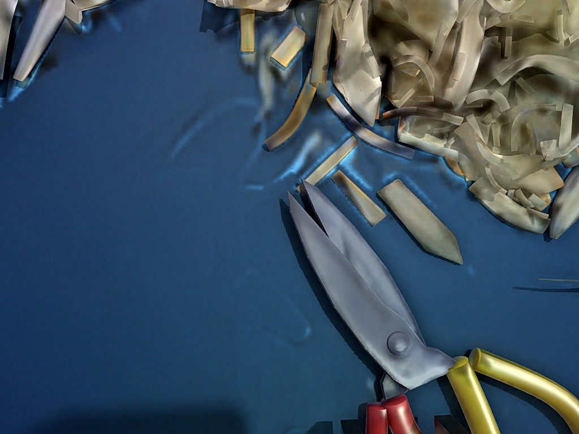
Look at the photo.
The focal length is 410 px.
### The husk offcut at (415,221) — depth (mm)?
196 mm or so.

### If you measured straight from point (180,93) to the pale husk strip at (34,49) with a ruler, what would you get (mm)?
Just about 74 mm.

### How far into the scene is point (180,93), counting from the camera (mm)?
The camera is 203 mm from point (180,93).

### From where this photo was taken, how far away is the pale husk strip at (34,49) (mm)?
The pale husk strip at (34,49) sits about 200 mm away.

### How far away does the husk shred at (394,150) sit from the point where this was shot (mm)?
About 199 mm from the camera.

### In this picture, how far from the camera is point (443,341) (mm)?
The depth is 196 mm.

